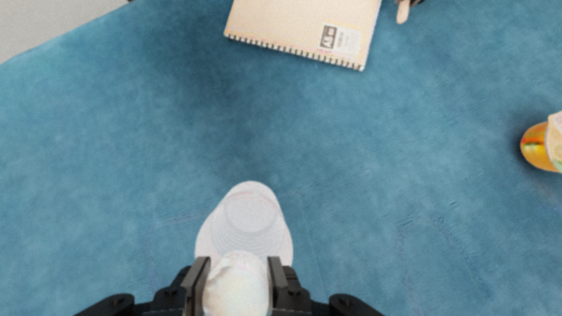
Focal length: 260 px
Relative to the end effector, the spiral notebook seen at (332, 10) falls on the right.
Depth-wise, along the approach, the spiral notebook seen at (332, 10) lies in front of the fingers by 0.22 metres.
